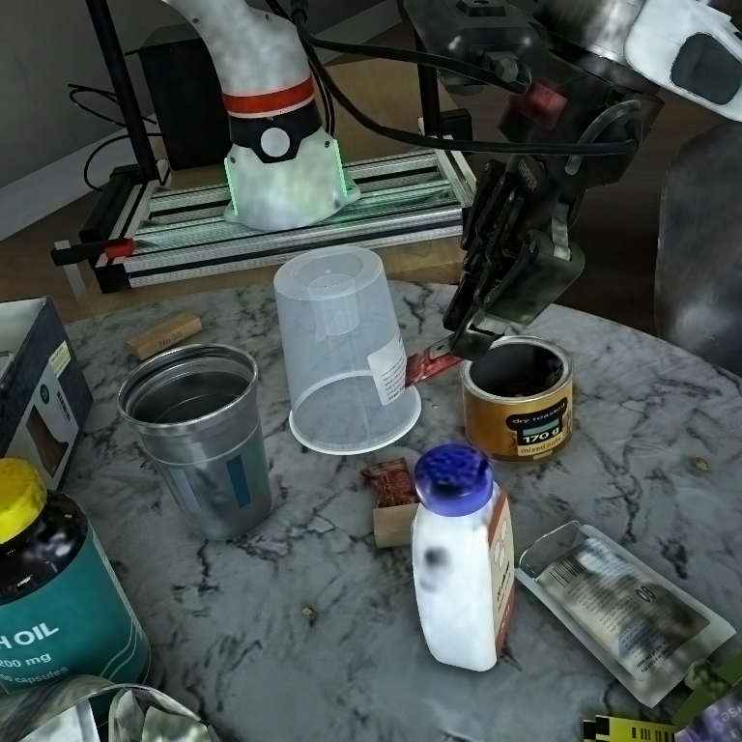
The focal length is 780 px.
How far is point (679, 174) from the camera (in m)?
1.042
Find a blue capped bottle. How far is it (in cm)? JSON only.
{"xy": [442, 564], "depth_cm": 39.6}
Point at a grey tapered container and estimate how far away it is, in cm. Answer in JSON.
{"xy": [194, 440], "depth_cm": 50.0}
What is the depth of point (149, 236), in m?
1.047
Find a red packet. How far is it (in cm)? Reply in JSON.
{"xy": [437, 363], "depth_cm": 47.8}
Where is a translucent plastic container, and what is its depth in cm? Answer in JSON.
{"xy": [331, 341], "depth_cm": 58.2}
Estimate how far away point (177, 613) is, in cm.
52.1
